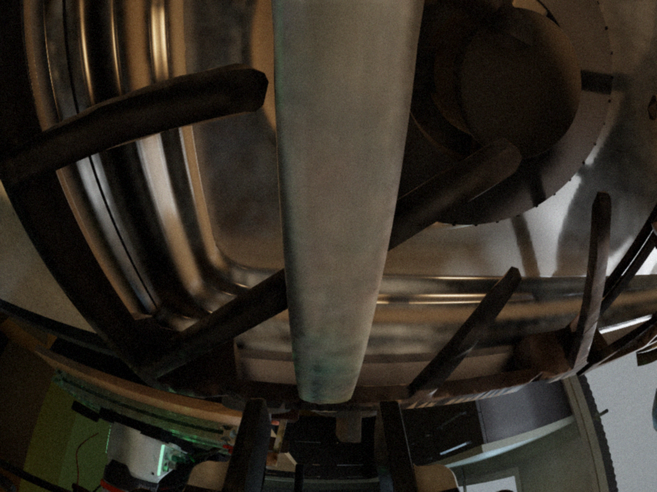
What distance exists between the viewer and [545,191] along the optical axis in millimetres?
87

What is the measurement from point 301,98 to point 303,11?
10 mm

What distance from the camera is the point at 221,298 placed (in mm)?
155

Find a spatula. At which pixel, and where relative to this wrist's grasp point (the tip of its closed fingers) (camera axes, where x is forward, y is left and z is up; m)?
[337,54], offset (-0.067, -0.003, 0.083)

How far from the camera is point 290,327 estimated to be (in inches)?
2.48

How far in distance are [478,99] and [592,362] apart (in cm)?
18.7

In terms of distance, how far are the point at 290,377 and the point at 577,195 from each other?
19.9 centimetres

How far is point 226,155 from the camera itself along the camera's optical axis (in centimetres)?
11.4

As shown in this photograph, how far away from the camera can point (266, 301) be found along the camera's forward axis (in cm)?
6.5

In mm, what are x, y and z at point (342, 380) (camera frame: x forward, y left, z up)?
(84, -4, -43)

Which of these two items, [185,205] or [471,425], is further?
[471,425]

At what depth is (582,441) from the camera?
0.77 meters

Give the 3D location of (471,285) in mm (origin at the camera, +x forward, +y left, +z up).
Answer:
(165, -91, -25)

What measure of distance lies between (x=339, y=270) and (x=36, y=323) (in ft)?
2.05

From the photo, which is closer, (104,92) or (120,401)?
(104,92)

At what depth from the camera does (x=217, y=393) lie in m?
0.12

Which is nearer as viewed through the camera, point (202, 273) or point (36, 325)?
point (202, 273)

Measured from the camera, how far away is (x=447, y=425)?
124.5 centimetres
